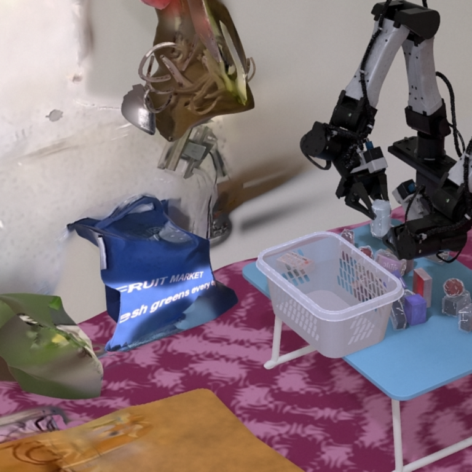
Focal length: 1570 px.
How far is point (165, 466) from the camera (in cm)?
319.5
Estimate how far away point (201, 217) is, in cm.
374.3
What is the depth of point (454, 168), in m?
2.984
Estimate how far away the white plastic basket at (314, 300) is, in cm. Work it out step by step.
True span: about 30.1 cm
Edges: (268, 248), (384, 334)
Apparent span = sqrt((384 - 268)^2 + (334 - 248)^2) = 144 px
Distance = focal length * true span / apparent span = 1570 * 30.1 / 144 = 328.2 cm
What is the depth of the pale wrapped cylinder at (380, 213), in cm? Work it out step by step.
True span: about 7.6 cm
Edges: (379, 236), (382, 199)
Apparent span = sqrt((382 - 379)^2 + (236 - 199)^2) = 37 px
Distance = focal length * true span / apparent span = 1570 * 7.6 / 37 = 322.5 cm
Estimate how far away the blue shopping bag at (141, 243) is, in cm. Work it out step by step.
True span: about 34.5 cm
Edges: (124, 194), (174, 334)
Apparent span = sqrt((174 - 124)^2 + (334 - 194)^2) = 149 px
Distance = focal length * true span / apparent span = 1570 * 34.5 / 149 = 363.5 cm
